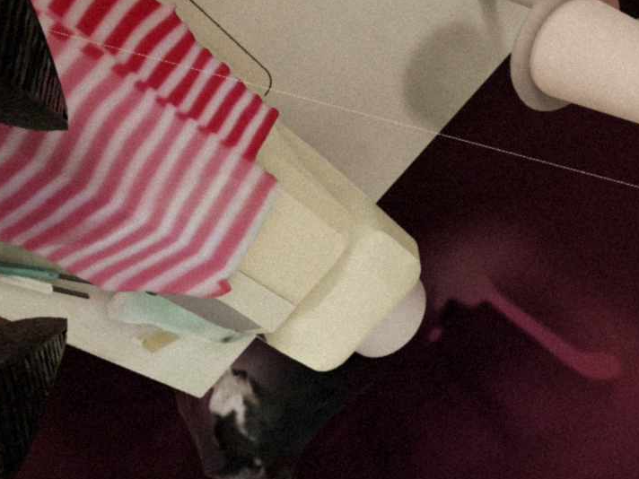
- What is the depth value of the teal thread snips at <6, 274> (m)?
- 0.565 m
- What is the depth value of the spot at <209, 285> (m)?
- 0.363 m
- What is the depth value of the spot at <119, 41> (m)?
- 0.294 m
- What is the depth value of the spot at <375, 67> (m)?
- 0.632 m
